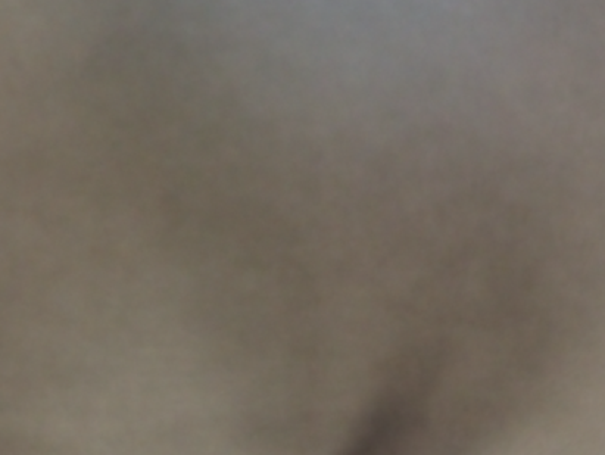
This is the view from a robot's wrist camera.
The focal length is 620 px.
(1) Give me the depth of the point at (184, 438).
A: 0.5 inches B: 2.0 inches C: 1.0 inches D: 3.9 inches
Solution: D
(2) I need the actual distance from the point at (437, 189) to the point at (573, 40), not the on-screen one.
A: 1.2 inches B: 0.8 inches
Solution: A
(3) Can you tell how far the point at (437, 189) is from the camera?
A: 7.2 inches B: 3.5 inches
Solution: B
